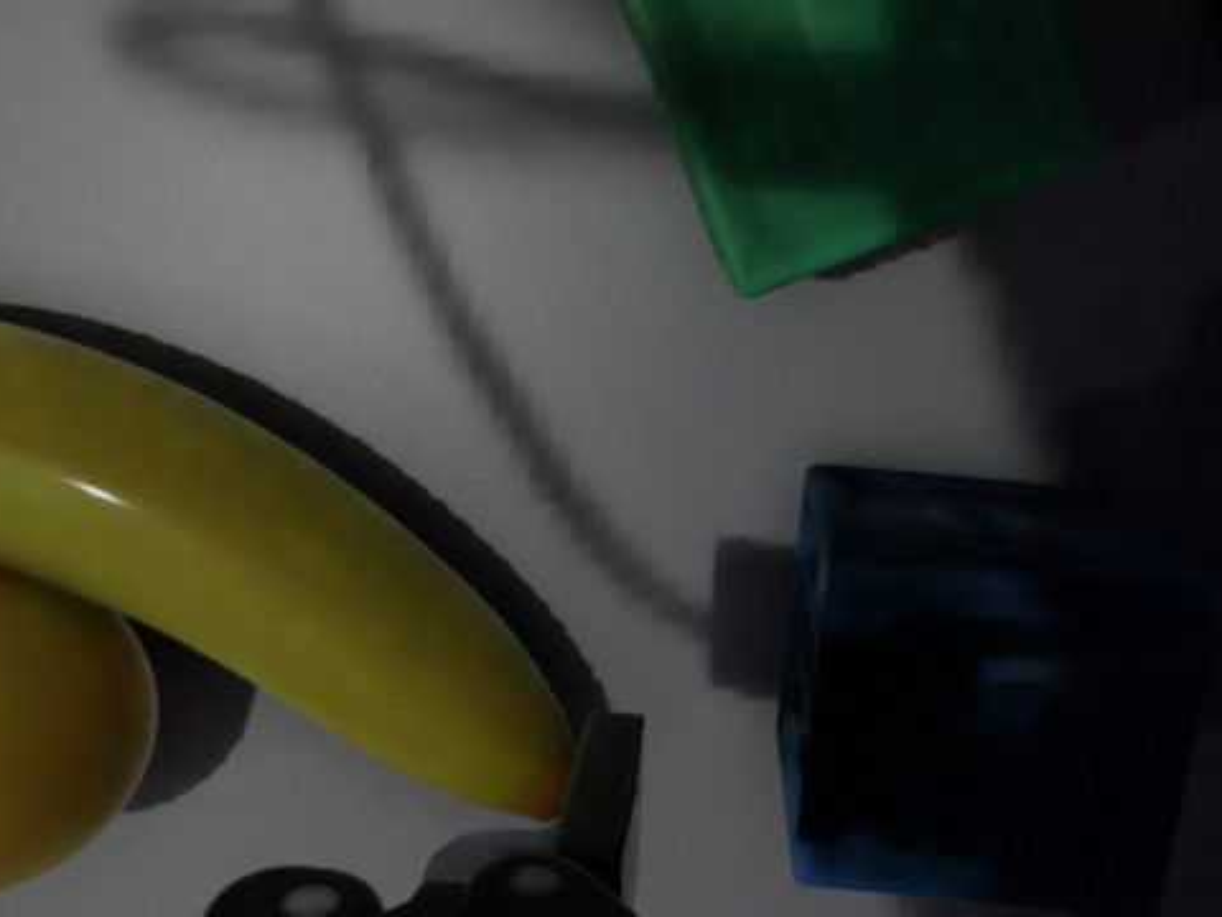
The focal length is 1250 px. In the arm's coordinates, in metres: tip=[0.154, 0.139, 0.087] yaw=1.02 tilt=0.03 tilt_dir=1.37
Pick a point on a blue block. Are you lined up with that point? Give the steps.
Blue block: pixel (955, 704)
Spot straight below the gripper: (916, 710)
Gap right in the image ~ 0.006 m
Gap up in the image ~ 0.002 m
Image right, in the arm's axes = (cos(yaw), sin(yaw)) = (cos(1.02), sin(1.02)) = (0.523, 0.852)
Image up, in the arm's axes = (-sin(yaw), cos(yaw)) = (-0.852, 0.523)
Move = gap right * image right + gap up * image up = 0.006 * (0.523, 0.852) + 0.002 * (-0.852, 0.523) = (0.001, 0.006) m
Target = tip + move = (0.154, 0.139) + (0.001, 0.006) = (0.155, 0.145) m
Distance to move = sqrt(0.001**2 + 0.006**2) = 0.006 m
Lined up (within 0.02 m)? 0.006 < 0.02, so yes
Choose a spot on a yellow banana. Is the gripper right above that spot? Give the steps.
Yellow banana: pixel (296, 582)
Spot straight below the gripper: (916, 710)
Gap right in the image ~ -0.098 m
Gap up in the image ~ 0.008 m
Image right, in the arm's axes = (cos(yaw), sin(yaw)) = (cos(1.02), sin(1.02)) = (0.523, 0.852)
Image up, in the arm's axes = (-sin(yaw), cos(yaw)) = (-0.852, 0.523)
Move = gap right * image right + gap up * image up = -0.098 * (0.523, 0.852) + 0.008 * (-0.852, 0.523) = (-0.058, -0.079) m
Target = tip + move = (0.154, 0.139) + (-0.058, -0.079) = (0.096, 0.060) m
Distance to move = sqrt((-0.058)**2 + (-0.079)**2) = 0.098 m
Lined up (within 0.02 m)? 0.098 >= 0.02, so no
